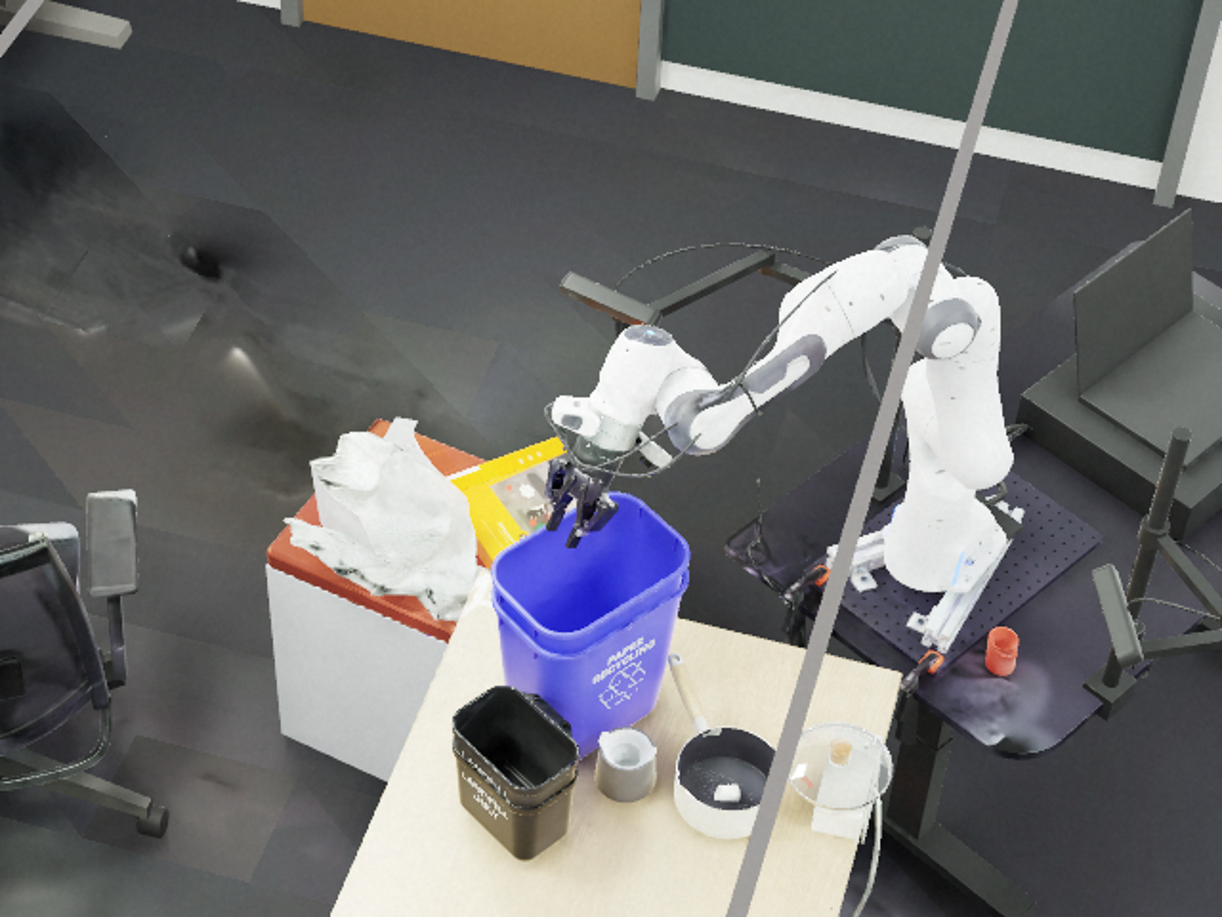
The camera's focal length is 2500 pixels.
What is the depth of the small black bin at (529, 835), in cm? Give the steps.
Physical size: about 18.1 cm
Edges: (458, 791), (570, 820)
Size in the image = sqrt((570 - 458)^2 + (820 - 791)^2) = 116 px
Depth = focal length * physical size / size in the image = 2500 * 18.1 / 116 = 390.1 cm
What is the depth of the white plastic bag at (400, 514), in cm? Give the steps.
Physical size: about 24.3 cm
Edges: (356, 582), (433, 466)
Size in the image = sqrt((433 - 356)^2 + (582 - 466)^2) = 139 px
Depth = focal length * physical size / size in the image = 2500 * 24.3 / 139 = 437.1 cm
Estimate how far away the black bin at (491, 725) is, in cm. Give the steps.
Physical size: about 19.6 cm
Edges: (473, 697), (563, 786)
Size in the image = sqrt((563 - 473)^2 + (786 - 697)^2) = 127 px
Depth = focal length * physical size / size in the image = 2500 * 19.6 / 127 = 385.8 cm
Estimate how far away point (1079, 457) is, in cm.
447.9
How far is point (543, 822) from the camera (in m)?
3.770
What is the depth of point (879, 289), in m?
3.653
